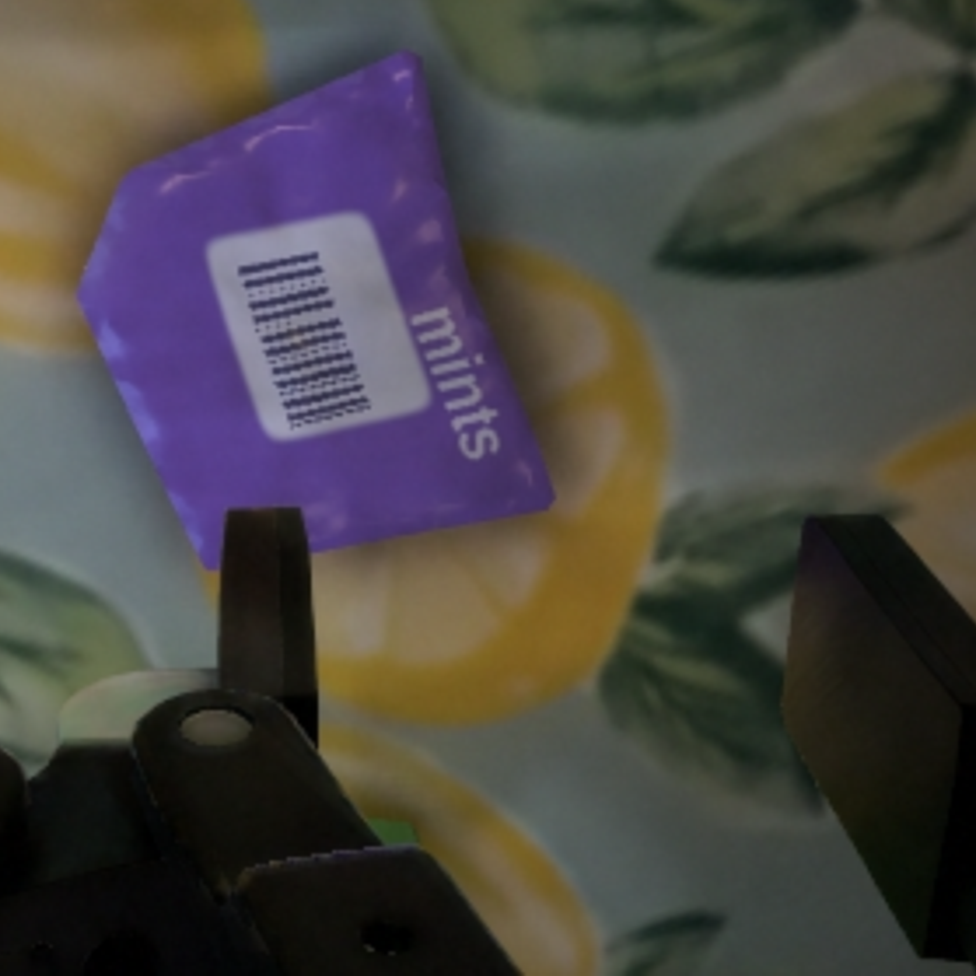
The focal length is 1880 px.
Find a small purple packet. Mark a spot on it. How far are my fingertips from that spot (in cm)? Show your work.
Where the fingertips would meet: pixel (536, 603), depth ≈ 17.4 cm
Small purple packet: pixel (330, 365), depth ≈ 26.1 cm
Forward = object depth - fingertip depth = 26.1 - 17.4 = 8.7 cm
Right of the fingertips ≈ -1.4 cm
Down from the fingertips ≈ -2.4 cm
Total distance = √(forward² + right² + down²) = √(8.7² + (-1.4)² + (-2.4)²) = 9.1 cm
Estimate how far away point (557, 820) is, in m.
0.294
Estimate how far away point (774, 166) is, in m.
0.260
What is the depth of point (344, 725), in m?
0.288
